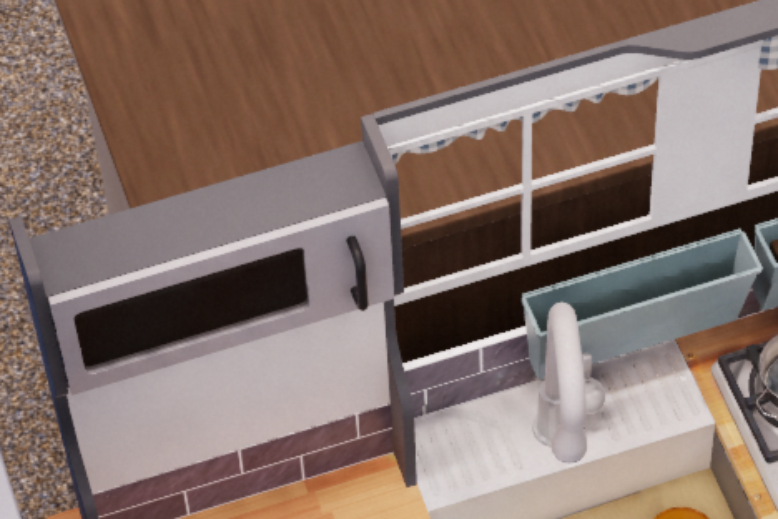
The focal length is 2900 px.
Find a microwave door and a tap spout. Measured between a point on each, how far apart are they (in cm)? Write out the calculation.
Microwave door: at (170, 295), depth ~ 265.2 cm
Tap spout: at (571, 444), depth ~ 287.1 cm
Gap across the image ~ 41.0 cm
Depth gap = 287.1 - 265.2 = 21.9 cm
Total distance = sqrt(gap across the image**2 + depth gap**2) = sqrt(41.0**2 + 21.9**2) = 46.5 cm
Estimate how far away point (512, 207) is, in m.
3.066
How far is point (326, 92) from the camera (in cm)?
315.7
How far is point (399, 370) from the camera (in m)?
2.920
